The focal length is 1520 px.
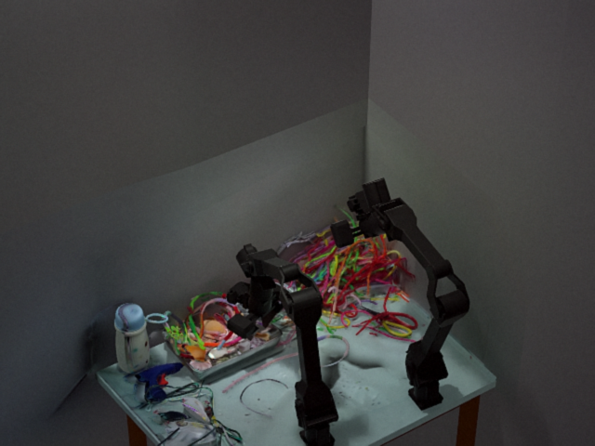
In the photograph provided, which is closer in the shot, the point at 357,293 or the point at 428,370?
the point at 428,370

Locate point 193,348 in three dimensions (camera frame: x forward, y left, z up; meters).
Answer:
(3.805, 0.259, -0.315)

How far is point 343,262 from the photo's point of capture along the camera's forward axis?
3.969 meters

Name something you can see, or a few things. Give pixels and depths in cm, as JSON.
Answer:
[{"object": "blue glue gun", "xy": [159, 376], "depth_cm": 376.2}]

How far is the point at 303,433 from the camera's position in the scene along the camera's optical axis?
142.15 inches

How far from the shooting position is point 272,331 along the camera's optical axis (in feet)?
12.710

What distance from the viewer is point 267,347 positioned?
3.842 metres

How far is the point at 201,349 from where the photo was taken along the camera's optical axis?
3.805 metres

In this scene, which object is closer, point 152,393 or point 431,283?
point 431,283

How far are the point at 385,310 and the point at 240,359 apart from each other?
417 mm

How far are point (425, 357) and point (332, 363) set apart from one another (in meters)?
0.303

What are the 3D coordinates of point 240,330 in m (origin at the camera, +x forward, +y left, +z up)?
(3.708, 0.139, -0.261)

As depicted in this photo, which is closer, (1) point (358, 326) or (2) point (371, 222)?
(2) point (371, 222)

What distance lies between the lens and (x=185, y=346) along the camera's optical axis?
3.820 metres

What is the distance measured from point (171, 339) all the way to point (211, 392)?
0.742 ft

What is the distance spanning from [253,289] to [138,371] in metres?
0.365

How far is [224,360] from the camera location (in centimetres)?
380.5

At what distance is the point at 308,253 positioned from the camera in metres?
3.950
